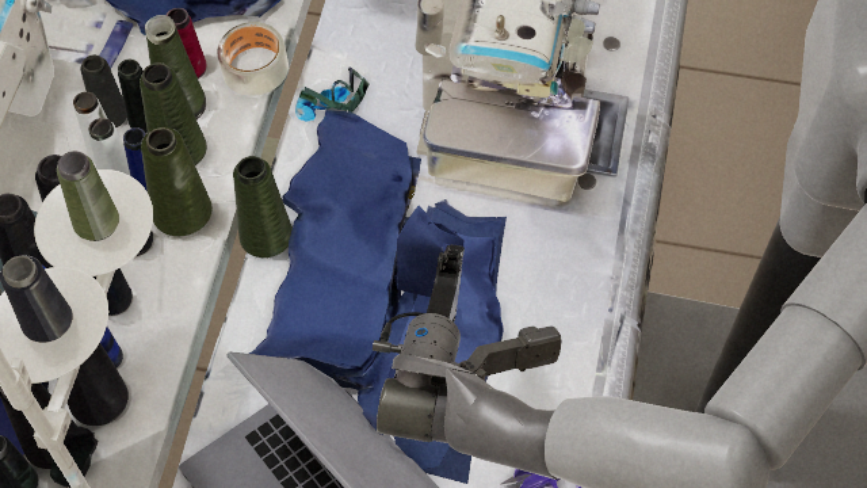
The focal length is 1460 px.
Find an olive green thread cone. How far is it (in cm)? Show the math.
Pixel: (271, 216)
Edge pixels: (235, 209), (284, 204)
Size in the image = sqrt((284 - 235)**2 + (209 - 204)**2) = 49 px
Actual size ~ 6.1 cm
Distance = focal length * actual size / size in the image = 1460 * 6.1 / 49 = 181.8 cm
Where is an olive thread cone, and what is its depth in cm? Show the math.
Pixel: (184, 208)
Edge pixels: (146, 186), (199, 176)
Size in the image = sqrt((199 - 146)**2 + (186 - 176)**2) = 54 px
Actual size ~ 6.7 cm
Distance = focal length * actual size / size in the image = 1460 * 6.7 / 54 = 181.1 cm
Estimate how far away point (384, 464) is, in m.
1.681
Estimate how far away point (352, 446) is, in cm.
165.8
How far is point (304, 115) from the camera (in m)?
2.023
